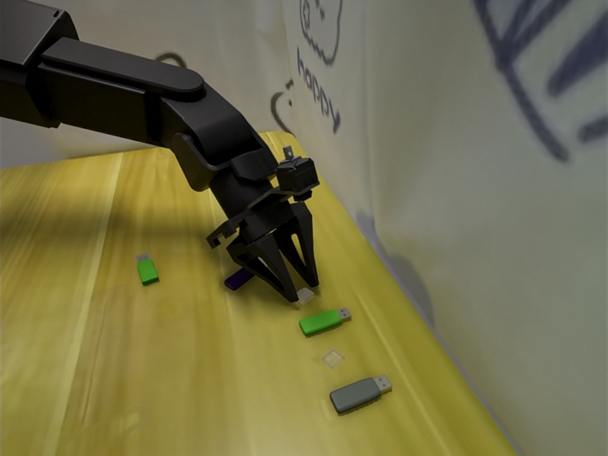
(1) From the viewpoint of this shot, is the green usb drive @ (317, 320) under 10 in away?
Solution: no
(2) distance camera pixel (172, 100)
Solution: 15.1 in
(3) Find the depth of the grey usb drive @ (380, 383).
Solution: 12.7 in
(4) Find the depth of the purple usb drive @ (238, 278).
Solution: 17.0 in
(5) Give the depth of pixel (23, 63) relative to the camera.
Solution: 14.1 in
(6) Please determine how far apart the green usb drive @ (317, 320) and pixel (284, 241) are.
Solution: 3.9 in
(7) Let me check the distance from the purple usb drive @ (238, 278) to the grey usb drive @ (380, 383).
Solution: 7.5 in
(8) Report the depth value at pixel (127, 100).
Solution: 15.1 in
